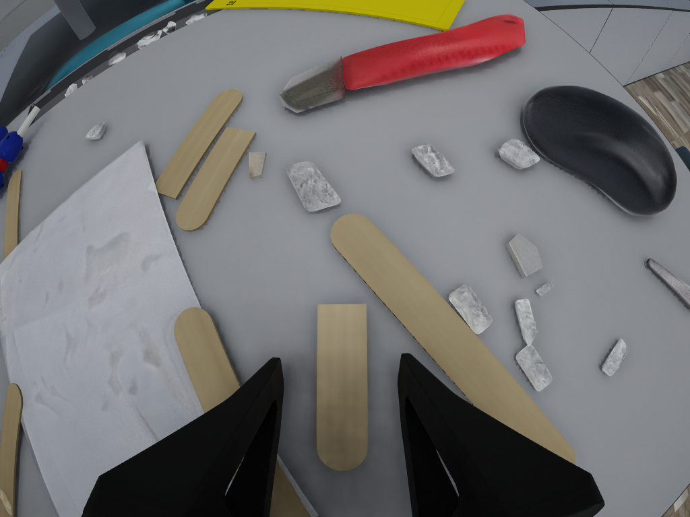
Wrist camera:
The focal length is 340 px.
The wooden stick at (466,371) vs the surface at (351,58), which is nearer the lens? the wooden stick at (466,371)
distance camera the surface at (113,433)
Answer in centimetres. 11.5 centimetres
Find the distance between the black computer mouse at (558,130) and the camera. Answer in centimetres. 13.8 centimetres
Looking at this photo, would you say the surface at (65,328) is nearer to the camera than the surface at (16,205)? yep
